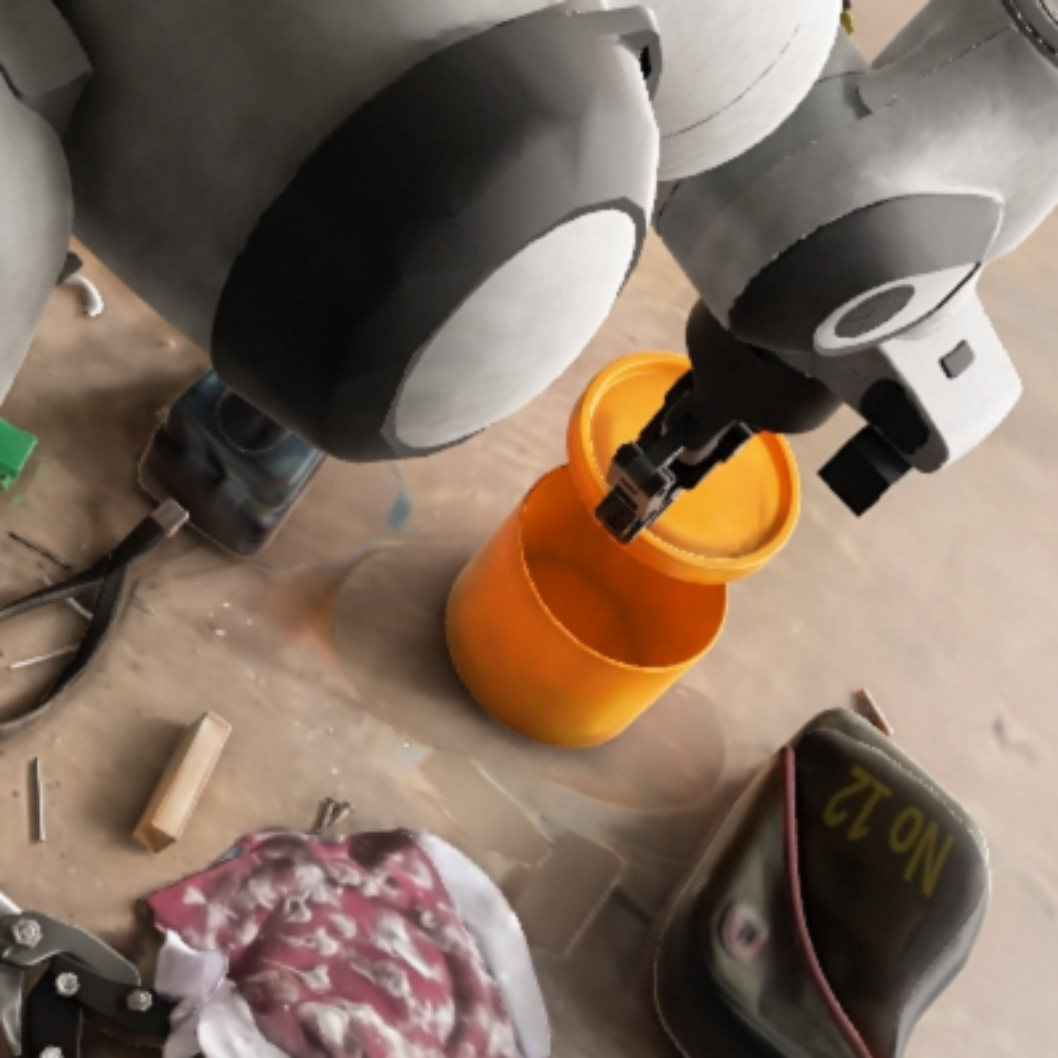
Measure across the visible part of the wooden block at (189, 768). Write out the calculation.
True size ≈ 6.9 cm
Opposite edges: (149, 850), (216, 715)
Size in pixels = √((216 − 149)² + (850 − 715)²) = 151 px
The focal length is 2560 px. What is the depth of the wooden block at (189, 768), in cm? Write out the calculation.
Depth = focal length × true size ÷ size in pixels = 2560 × 6.9 ÷ 151 = 117.0 cm
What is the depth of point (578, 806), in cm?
124.2
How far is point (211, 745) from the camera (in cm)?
114.2
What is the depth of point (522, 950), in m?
1.178
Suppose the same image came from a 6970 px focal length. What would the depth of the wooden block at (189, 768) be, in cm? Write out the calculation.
Depth = focal length × true size ÷ size in pixels = 6970 × 6.9 ÷ 151 = 318.5 cm
